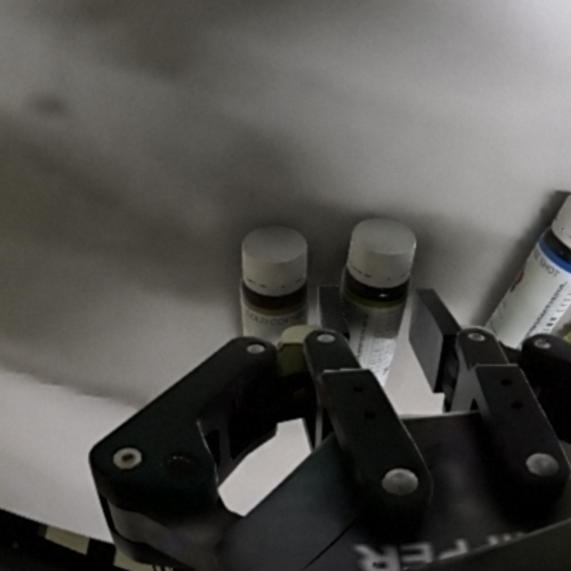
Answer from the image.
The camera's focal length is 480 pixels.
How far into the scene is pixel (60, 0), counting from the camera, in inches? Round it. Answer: 5 in
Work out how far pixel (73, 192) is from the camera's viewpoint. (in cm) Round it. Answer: 16 cm
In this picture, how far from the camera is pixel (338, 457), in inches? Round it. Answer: 3 in
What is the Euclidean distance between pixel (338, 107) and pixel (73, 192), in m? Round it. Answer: 0.10 m
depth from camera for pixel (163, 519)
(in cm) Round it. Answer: 8 cm
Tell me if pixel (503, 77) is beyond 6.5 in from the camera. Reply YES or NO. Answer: NO
